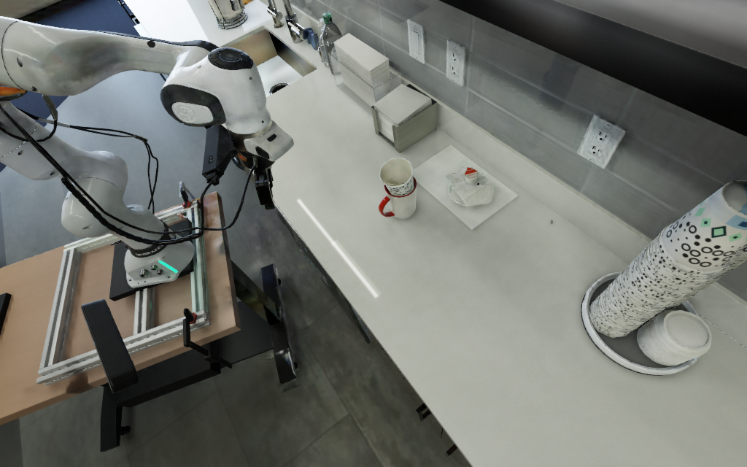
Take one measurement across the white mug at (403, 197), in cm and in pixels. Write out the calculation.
Real size ~ 8.5 cm
Edge pixels: (385, 196), (415, 198)
Apparent size = sqrt((415 - 385)**2 + (198 - 196)**2) = 30 px
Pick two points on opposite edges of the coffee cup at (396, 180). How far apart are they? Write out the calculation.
Real size ~ 10.1 cm
Edge pixels: (396, 157), (396, 196)
Apparent size = 196 - 157 = 39 px
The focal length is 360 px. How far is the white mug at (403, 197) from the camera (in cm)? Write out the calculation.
Distance = focal length * real size / apparent size = 360 * 8.5 / 30 = 102.0 cm
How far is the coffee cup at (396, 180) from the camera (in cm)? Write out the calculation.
Distance = focal length * real size / apparent size = 360 * 10.1 / 39 = 93.2 cm
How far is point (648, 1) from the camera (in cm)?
33.7
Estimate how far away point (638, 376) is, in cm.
74.4
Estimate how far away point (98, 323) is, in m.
0.551
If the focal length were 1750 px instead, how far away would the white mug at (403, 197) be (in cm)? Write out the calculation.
Distance = focal length * real size / apparent size = 1750 * 8.5 / 30 = 495.8 cm
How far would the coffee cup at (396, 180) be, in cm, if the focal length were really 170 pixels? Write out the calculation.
Distance = focal length * real size / apparent size = 170 * 10.1 / 39 = 44.0 cm
